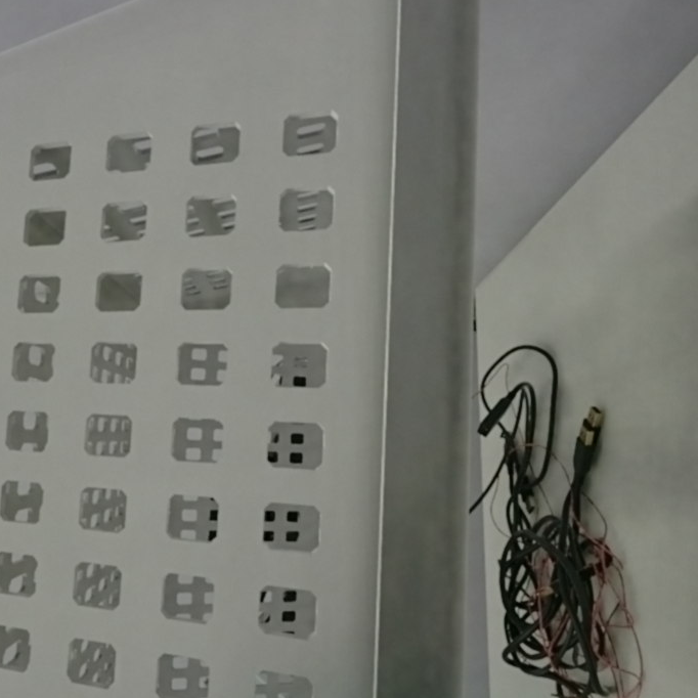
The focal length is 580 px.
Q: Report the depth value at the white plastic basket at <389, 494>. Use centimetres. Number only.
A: 6.1
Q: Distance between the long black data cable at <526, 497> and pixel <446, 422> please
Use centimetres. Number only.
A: 58.2
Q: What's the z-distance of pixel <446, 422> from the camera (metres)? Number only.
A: 0.063
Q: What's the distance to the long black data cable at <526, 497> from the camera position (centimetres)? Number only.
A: 60.1
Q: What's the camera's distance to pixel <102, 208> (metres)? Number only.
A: 0.086
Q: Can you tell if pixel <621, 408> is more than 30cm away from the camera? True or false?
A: True
